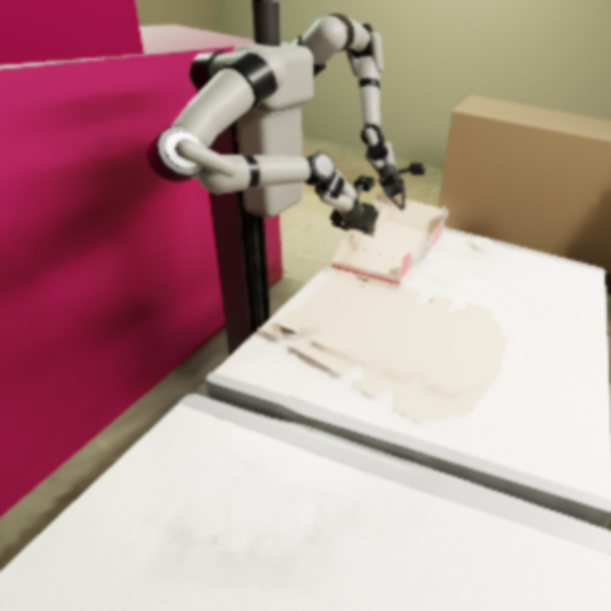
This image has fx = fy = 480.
**How far from the camera would you say the cardboard blank at x=443, y=344 is in m? Number only.**
0.94

**Does the surface at x=199, y=505 appear closer to the camera than the surface at x=113, y=390 in this picture?**
yes

**How do the surface at x=294, y=141 and the surface at x=47, y=206 compare, which is closer to the camera?**
surface at x=294, y=141

**depth from camera for the surface at x=173, y=543
(in m) Number only.**
0.66

